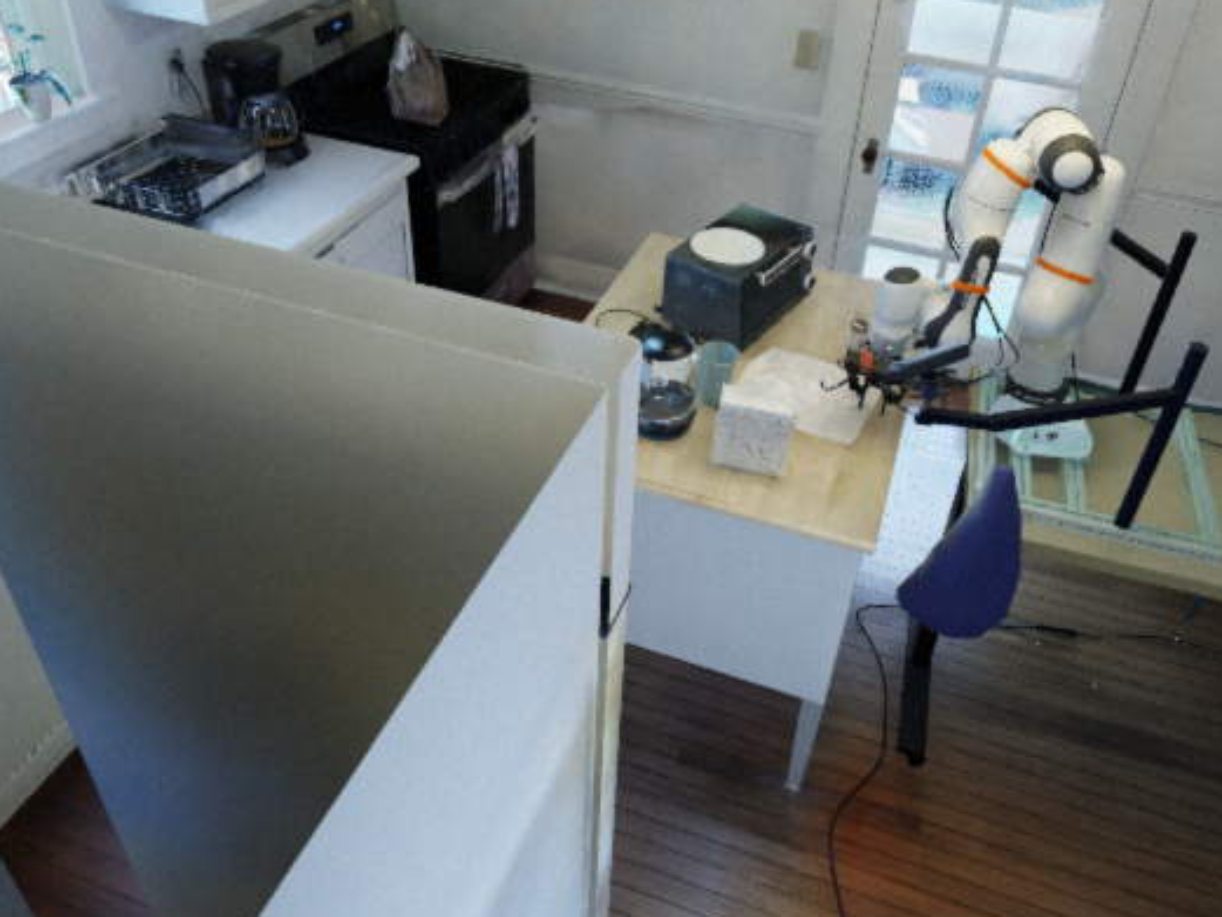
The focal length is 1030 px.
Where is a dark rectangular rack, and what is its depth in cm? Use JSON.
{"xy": [238, 146], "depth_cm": 289.9}
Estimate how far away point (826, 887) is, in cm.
232.7
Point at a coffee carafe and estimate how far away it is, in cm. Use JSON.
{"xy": [275, 123], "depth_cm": 301.7}
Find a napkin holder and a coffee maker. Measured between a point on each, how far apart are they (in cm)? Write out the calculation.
Napkin holder: pixel (730, 430), depth ≈ 204.6 cm
Coffee maker: pixel (261, 76), depth ≈ 295.5 cm
Offset in the image plane ≈ 160.1 cm
Depth offset = 295.5 − 204.6 = 90.9 cm
Straight-line distance = √(offset in the image plane² + depth offset²) = √(160.1² + 90.9²) = 184.1 cm
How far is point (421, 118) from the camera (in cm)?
331.1
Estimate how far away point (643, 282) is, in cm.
269.5
